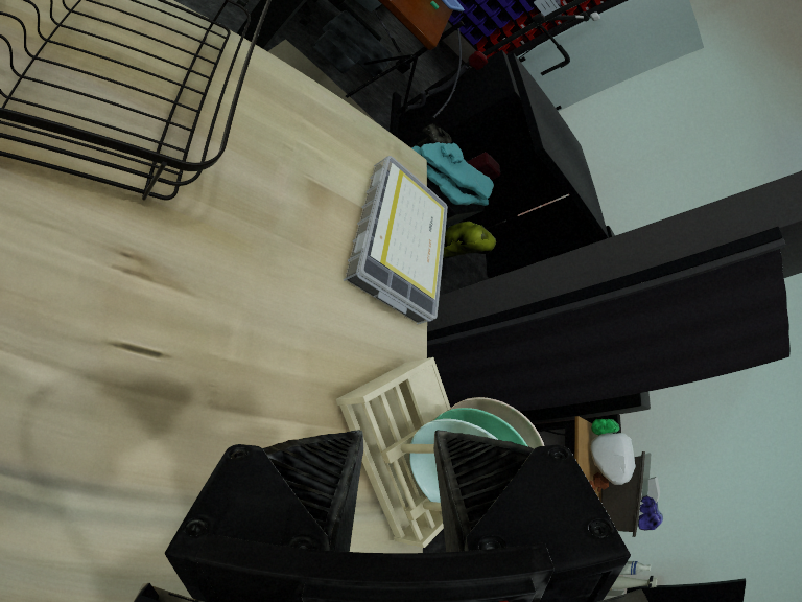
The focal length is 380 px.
What 3D move, in the hand's own frame, puts the fingertips on the grey plastic case at <387, 254>, in centimeters?
1.4 centimeters left, 3.2 centimeters up, 30.0 centimeters forward

gap between jaw tips and point <171, 425>, in centimeters?
20.8 centimeters

Tell me how far the end effector's fingertips are from the black wire rack at <93, 137>. Use centimeters.
25.3 centimeters

In the wrist camera image, what side-to-side and up-down translation aligns the tool tip with point <251, 153>, in centimeters?
16.3 centimeters left, 15.3 centimeters up

whats the distance gripper tips -> point <269, 342>
Use centimeters.
21.8 centimeters

Please report the distance between the lens and point <251, 153>. Use centimeters.
37.6 centimeters

